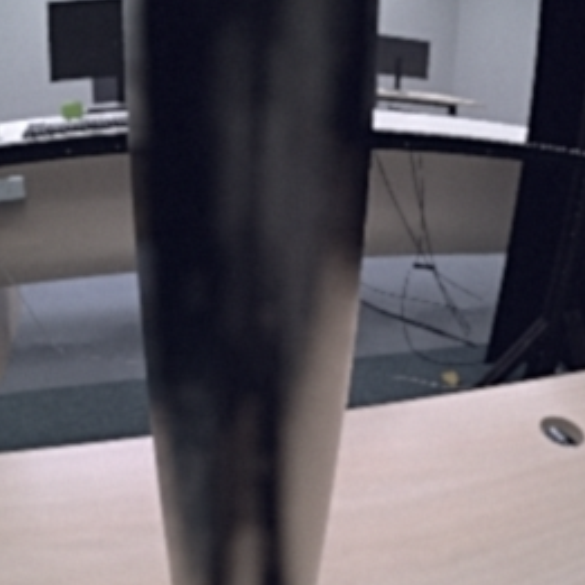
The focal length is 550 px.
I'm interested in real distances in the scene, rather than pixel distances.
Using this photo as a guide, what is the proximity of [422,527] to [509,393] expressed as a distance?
0.752ft

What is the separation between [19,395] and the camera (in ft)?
4.935

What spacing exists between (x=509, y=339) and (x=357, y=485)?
1.416 meters

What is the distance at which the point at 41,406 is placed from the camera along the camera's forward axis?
1463 mm

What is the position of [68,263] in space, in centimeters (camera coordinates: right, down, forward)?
(-63.8, -9.5, 149.4)

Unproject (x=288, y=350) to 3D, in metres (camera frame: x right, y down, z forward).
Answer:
(0.000, 0.004, 0.038)

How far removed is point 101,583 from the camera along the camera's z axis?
302 millimetres

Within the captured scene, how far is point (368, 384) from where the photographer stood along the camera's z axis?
1.689 meters

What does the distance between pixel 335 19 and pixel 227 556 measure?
44 millimetres

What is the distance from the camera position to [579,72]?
4.413ft

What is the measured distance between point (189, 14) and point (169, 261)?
1.6 cm

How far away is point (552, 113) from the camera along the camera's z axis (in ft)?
4.544

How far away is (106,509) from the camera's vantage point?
363 mm

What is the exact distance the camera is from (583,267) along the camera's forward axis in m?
1.371

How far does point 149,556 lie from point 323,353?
0.349m

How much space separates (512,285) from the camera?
1.578 meters

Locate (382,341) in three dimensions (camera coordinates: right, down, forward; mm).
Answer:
(322, 173, 1959)
